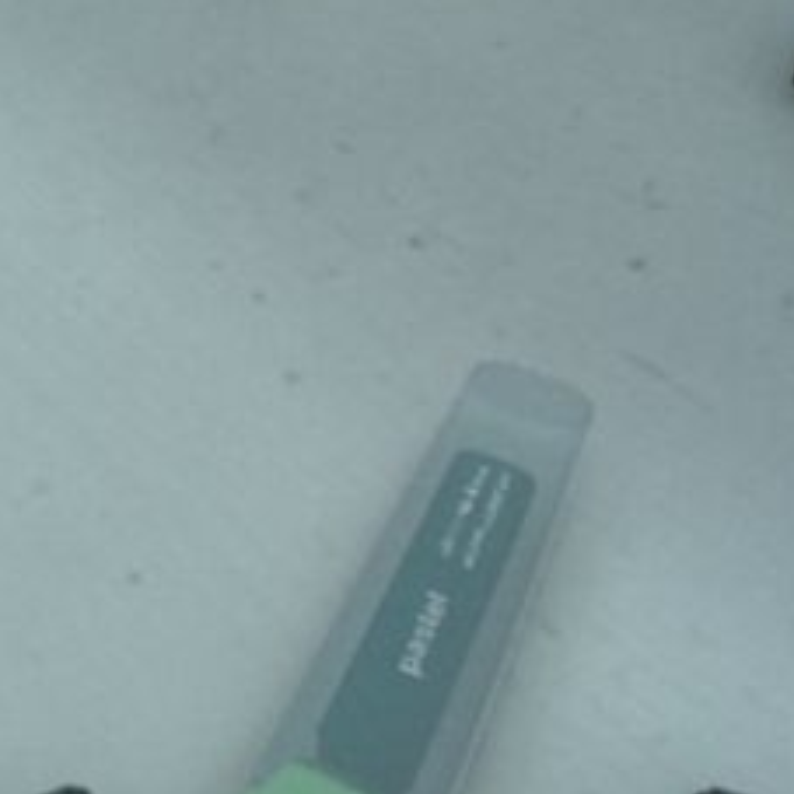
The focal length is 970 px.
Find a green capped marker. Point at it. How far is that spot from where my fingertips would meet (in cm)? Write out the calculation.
Where the fingertips would meet: at (384, 756), depth: about 9.5 cm
Green capped marker: at (362, 690), depth: about 12.6 cm
Forward = object depth - fingertip depth = 12.6 - 9.5 = 3.1 cm
Right of the fingertips: about -0.1 cm
Down from the fingertips: about 0.5 cm
Distance = sqrt(forward^2 + right^2 + down^2) = sqrt(3.1^2 + (-0.1)^2 + 0.5^2) = 3.1 cm
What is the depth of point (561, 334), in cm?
19.7
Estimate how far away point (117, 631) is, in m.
0.15
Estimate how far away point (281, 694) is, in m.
0.14
